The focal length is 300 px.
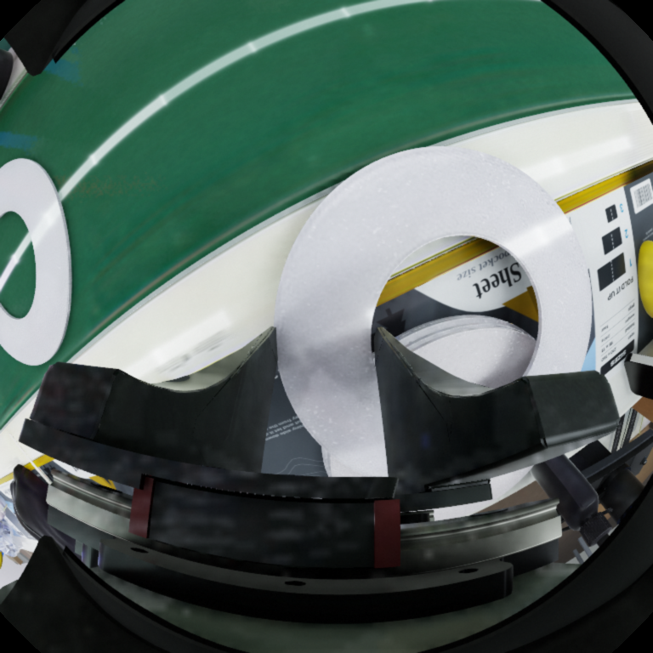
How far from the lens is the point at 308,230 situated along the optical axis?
13.7 centimetres

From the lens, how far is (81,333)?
0.613ft

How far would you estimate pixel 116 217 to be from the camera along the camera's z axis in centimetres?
16.0

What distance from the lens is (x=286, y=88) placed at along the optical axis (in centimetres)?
13.9

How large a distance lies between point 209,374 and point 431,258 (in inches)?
5.59

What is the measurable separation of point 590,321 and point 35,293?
0.426 metres

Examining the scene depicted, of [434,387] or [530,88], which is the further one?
[530,88]

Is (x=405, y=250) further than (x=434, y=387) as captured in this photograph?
Yes

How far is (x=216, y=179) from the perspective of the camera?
0.514ft

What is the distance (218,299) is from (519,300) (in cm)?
20.2

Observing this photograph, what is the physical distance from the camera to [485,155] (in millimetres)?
126

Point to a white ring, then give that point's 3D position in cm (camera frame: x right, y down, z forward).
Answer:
(437, 184), at (5.5, -7.1, 13.0)

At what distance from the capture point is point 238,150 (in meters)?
0.151

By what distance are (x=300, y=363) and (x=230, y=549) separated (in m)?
0.125

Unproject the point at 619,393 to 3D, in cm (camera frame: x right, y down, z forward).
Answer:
(32.9, 7.5, 21.4)

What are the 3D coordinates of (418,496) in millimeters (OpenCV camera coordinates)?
(25, 45, 68)

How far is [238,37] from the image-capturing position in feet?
0.405

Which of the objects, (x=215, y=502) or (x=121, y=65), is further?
(x=121, y=65)
